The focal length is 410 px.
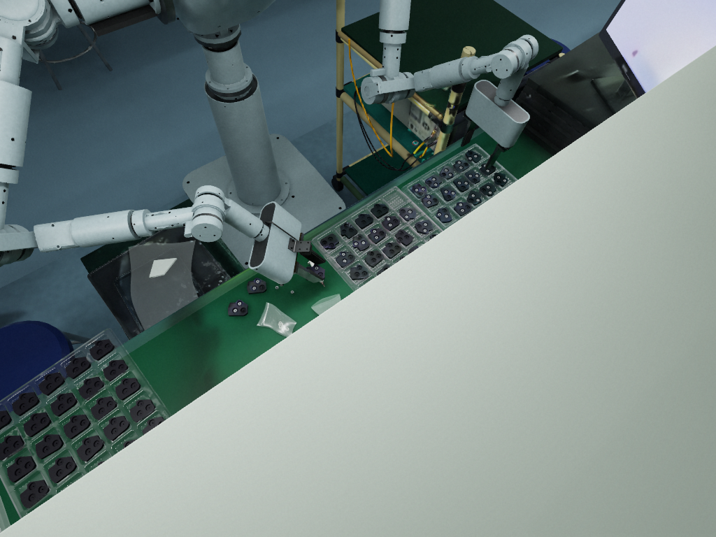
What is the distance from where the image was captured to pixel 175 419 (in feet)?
1.126

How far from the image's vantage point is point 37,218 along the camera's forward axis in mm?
1977

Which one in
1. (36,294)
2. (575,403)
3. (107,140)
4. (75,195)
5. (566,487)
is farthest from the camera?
(107,140)

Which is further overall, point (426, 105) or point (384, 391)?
point (426, 105)

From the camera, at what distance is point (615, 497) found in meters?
0.331

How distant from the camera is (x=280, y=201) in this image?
5.427 ft

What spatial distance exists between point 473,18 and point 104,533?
5.333 ft

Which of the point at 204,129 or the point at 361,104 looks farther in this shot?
the point at 204,129

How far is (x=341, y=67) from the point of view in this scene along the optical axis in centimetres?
147.9

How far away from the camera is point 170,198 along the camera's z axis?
206.4 centimetres

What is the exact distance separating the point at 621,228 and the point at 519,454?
277 mm

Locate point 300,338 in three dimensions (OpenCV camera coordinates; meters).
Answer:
(-0.053, 0.064, 0.380)

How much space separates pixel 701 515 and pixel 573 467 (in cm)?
10.2

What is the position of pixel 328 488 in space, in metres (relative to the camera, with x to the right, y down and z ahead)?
(-0.023, 0.174, 0.325)

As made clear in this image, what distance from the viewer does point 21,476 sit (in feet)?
2.664

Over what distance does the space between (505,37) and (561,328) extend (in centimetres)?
130.1

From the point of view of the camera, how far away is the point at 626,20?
1.138 meters
